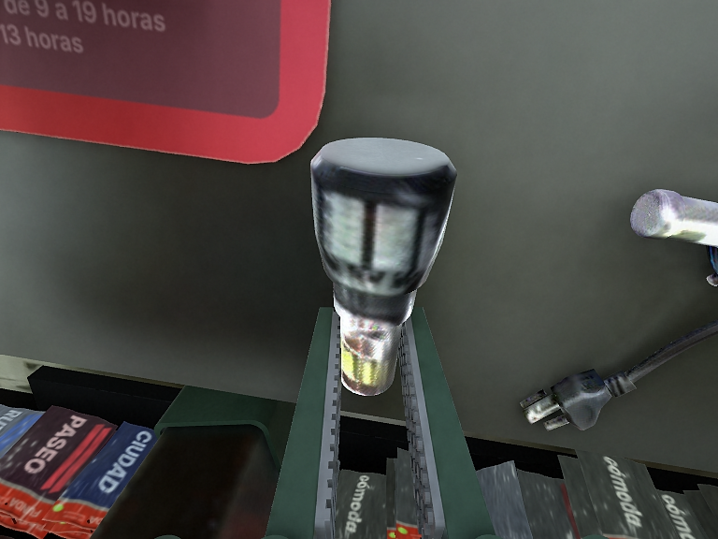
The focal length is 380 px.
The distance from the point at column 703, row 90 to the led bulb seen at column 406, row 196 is 4.8 inches.
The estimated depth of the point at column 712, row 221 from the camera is 4.6 inches.
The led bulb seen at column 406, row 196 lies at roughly 3.3 inches from the camera.
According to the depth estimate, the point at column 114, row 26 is 5.3 inches from the camera.
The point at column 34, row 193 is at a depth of 6.7 inches.
